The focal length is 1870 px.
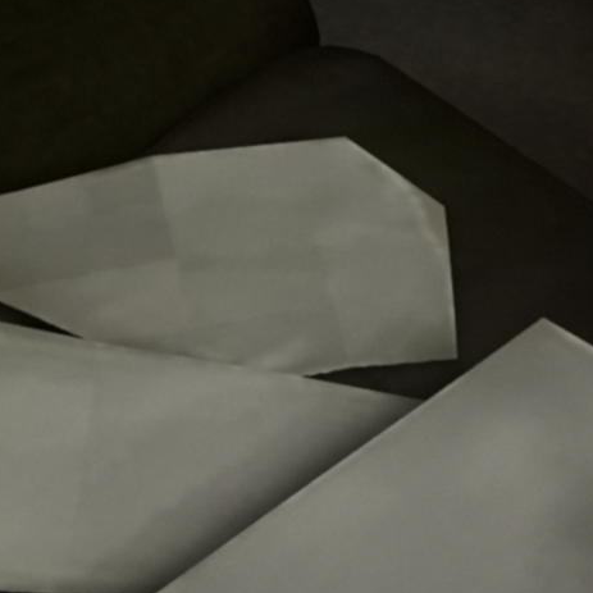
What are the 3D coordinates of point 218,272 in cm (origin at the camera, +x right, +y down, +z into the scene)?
(-3.6, -1.1, 86.7)

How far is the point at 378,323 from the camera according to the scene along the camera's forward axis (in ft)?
2.797

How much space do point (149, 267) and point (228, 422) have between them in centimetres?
9.4

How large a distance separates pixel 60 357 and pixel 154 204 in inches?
3.78

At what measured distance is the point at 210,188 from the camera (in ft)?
2.952

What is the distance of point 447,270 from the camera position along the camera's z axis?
2.879ft

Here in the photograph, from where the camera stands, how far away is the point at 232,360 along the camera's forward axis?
0.840 m

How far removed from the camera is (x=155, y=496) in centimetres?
78.9

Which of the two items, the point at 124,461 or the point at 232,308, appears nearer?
the point at 124,461

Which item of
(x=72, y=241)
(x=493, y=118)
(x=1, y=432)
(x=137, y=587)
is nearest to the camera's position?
(x=137, y=587)

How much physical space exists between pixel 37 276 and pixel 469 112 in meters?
0.777

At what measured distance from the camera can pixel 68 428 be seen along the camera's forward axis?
813mm

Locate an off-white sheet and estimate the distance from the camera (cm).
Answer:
(265, 276), 86.6 cm

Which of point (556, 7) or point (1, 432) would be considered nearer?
point (1, 432)

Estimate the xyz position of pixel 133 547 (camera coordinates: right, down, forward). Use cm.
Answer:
(-6.7, 10.4, 77.1)

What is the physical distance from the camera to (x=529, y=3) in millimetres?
1678

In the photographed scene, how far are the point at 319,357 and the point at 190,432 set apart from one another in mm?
70

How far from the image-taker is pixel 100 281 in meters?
0.862
